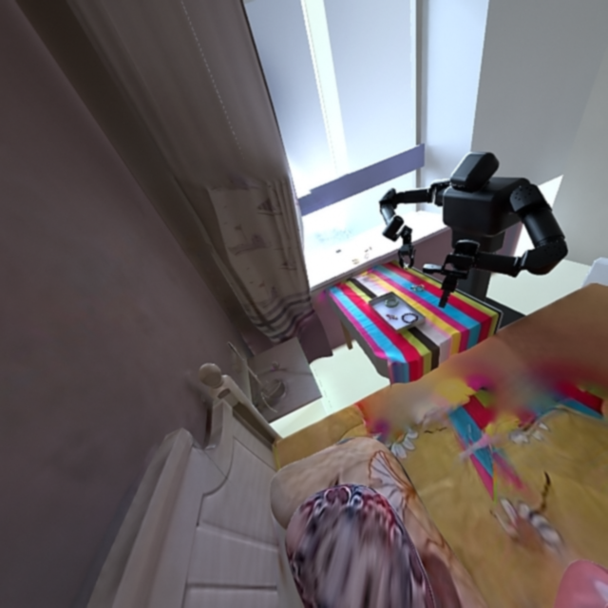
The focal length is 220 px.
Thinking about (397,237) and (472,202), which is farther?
(397,237)

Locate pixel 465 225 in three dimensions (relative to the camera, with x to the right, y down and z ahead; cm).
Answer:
(88.3, -43.0, 118.7)

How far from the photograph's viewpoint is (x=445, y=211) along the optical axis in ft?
4.133

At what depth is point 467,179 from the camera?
1010 mm

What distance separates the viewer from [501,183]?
101.8cm

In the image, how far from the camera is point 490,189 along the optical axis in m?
1.016

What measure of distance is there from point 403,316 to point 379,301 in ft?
0.692

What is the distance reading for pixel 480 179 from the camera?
0.999 metres

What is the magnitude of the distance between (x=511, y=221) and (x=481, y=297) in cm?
53.7

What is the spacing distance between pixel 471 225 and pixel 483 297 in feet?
1.812

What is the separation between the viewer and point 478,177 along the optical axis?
39.09 inches

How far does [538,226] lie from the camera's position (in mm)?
869

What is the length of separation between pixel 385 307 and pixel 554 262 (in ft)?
2.337

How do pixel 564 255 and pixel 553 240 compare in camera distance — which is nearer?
pixel 564 255

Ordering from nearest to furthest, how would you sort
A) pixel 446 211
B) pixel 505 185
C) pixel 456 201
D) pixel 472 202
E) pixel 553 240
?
pixel 553 240, pixel 505 185, pixel 472 202, pixel 456 201, pixel 446 211

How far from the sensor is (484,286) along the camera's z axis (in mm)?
1373

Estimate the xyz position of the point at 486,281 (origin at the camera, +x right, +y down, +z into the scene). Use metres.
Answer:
(1.148, -0.140, 1.358)
